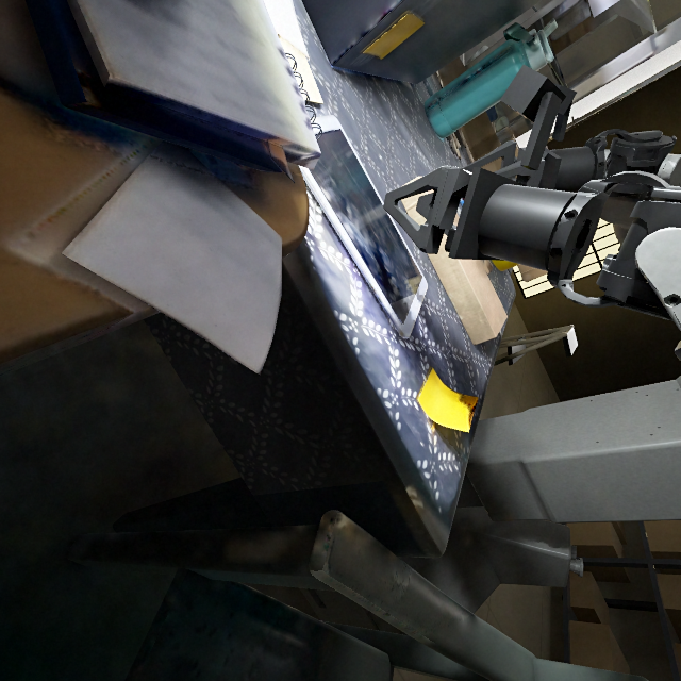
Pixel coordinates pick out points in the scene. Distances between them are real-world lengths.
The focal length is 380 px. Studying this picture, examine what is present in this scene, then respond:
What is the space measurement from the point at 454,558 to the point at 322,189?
87.2 cm

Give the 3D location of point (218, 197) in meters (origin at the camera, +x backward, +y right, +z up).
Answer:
(-0.192, -0.062, 0.073)

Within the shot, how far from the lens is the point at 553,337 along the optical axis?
2039 mm

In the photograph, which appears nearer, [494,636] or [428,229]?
[428,229]

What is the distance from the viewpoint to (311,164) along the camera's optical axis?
265mm

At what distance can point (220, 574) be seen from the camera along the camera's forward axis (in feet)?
1.357

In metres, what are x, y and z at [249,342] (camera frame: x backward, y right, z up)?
(-0.182, -0.044, -0.001)

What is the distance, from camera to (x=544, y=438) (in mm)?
729

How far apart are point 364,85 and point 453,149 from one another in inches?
15.30

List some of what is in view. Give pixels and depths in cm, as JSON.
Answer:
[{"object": "tablet", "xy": [378, 230], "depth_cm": 45.5}, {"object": "spiral notebook", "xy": [128, 75], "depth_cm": 14.5}, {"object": "water bottle lid", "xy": [541, 51], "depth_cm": 71.6}, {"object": "teal water bottle", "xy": [449, 102], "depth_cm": 81.2}, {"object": "white paper", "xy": [189, 259], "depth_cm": 16.6}, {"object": "yellow sticky note", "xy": [435, 398], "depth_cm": 44.2}]

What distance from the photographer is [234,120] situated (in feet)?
0.622

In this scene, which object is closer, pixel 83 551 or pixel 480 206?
pixel 480 206

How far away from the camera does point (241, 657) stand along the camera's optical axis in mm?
454

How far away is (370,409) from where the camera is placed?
0.332 metres

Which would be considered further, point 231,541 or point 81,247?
point 231,541

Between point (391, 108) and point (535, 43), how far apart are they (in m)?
0.310

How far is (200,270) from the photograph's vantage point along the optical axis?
169 millimetres

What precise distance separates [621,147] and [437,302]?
0.975ft
